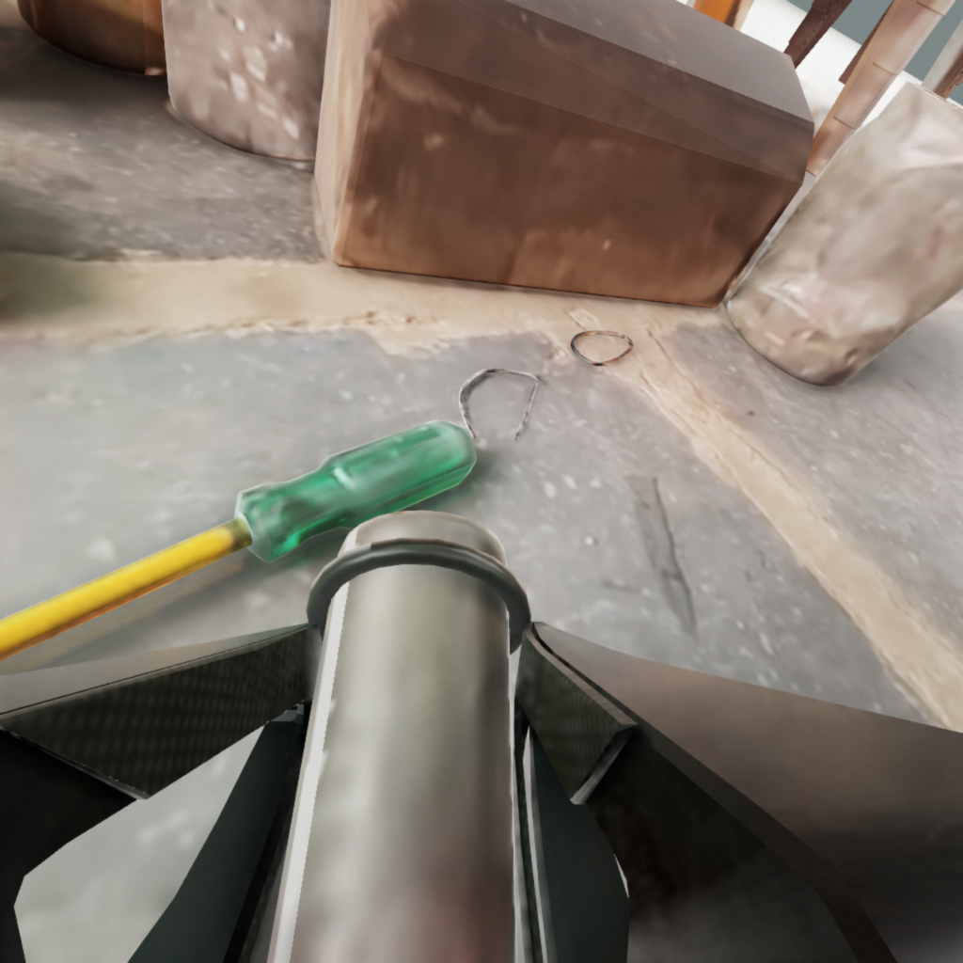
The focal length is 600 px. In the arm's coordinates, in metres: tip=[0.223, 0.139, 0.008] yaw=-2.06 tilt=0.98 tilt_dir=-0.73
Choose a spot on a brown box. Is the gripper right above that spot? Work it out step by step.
Brown box: pixel (576, 165)
Going straight down, the gripper lands at: (409, 679)
Gap right in the picture ≈ 0.065 m
Gap up in the picture ≈ 0.271 m
Picture right, in the arm's axes = (cos(yaw), sin(yaw)) = (cos(-2.06), sin(-2.06)) = (-0.470, -0.883)
Picture up, in the arm's axes = (-sin(yaw), cos(yaw)) = (0.883, -0.470)
Move = gap right × picture right + gap up × picture up = 0.065 × (-0.470, -0.883) + 0.271 × (0.883, -0.470) = (0.209, -0.185) m
Target = tip + move = (0.223, 0.139) + (0.209, -0.185) = (0.432, -0.046) m
Distance to move = √(0.209² + (-0.185)²) = 0.279 m
Lined up (within 0.02 m)? 0.279 ≥ 0.02, so no
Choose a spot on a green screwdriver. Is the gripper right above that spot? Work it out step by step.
Green screwdriver: pixel (337, 492)
Going straight down, the gripper lands at: (409, 679)
Gap right in the picture ≈ -0.015 m
Gap up in the picture ≈ 0.081 m
Picture right, in the arm's axes = (cos(yaw), sin(yaw)) = (cos(-2.06), sin(-2.06)) = (-0.470, -0.883)
Picture up, in the arm's axes = (-sin(yaw), cos(yaw)) = (0.883, -0.470)
Move = gap right × picture right + gap up × picture up = -0.015 × (-0.470, -0.883) + 0.081 × (0.883, -0.470) = (0.079, -0.025) m
Target = tip + move = (0.223, 0.139) + (0.079, -0.025) = (0.302, 0.114) m
Distance to move = √(0.079² + (-0.025)²) = 0.083 m
Lined up (within 0.02 m)? 0.083 ≥ 0.02, so no
